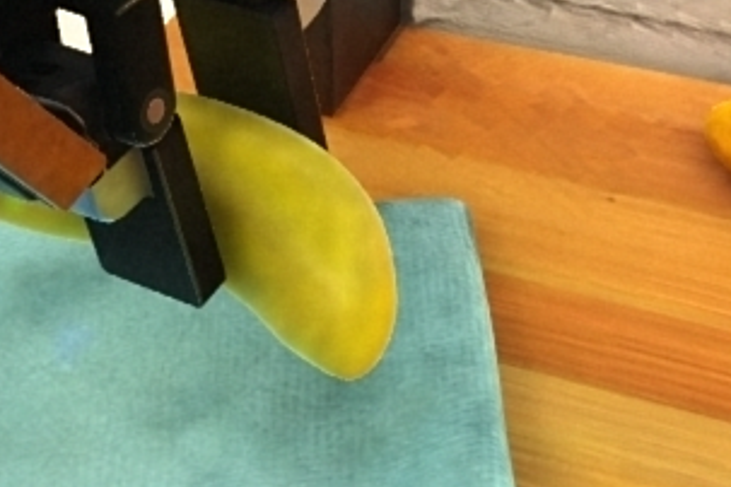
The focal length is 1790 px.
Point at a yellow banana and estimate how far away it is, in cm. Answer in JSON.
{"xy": [285, 251], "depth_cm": 27.9}
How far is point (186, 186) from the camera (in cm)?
27.5
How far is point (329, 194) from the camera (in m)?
0.284
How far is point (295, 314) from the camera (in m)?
0.278
